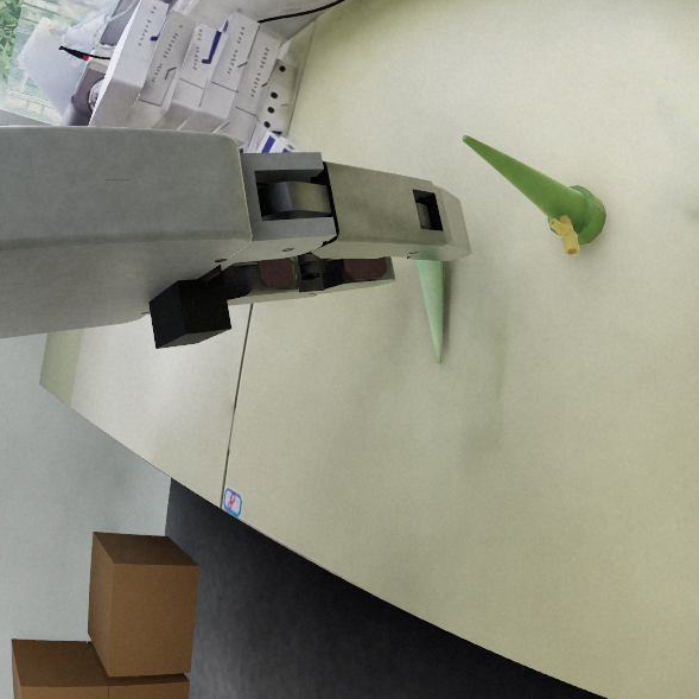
**Question:** Quick one: depth of the green cone @ x=436, y=310?
A) 67 mm
B) 115 mm
C) 345 mm
D) 200 mm
**Answer:** C) 345 mm

**Question:** what depth is point x=180, y=201 at
A) 295 mm
B) 169 mm
C) 97 mm
D) 516 mm
**Answer:** B) 169 mm

**Question:** how far away is point x=353, y=640 from the camera in this shot
A) 1417 mm
B) 2357 mm
C) 852 mm
D) 513 mm
**Answer:** A) 1417 mm

